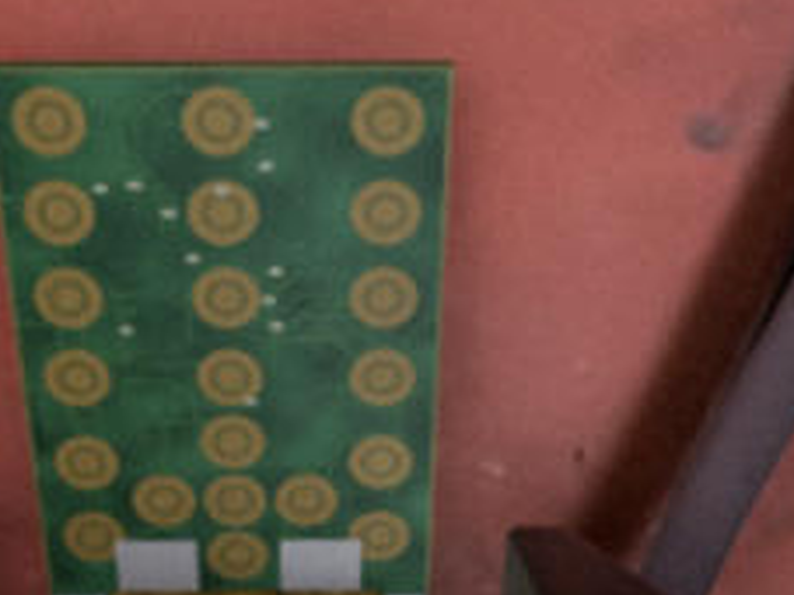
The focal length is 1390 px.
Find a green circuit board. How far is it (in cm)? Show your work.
Location: (267, 390)
Edges: (14, 341), (440, 341)
Size in the image = 440 - 14 = 426 px
True size ~ 3.3 cm
Distance from the camera = focal length * true size / size in the image = 1390 * 3.3 / 426 = 10.8 cm
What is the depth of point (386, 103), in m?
0.098
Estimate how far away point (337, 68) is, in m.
0.097
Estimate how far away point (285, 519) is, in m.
0.117
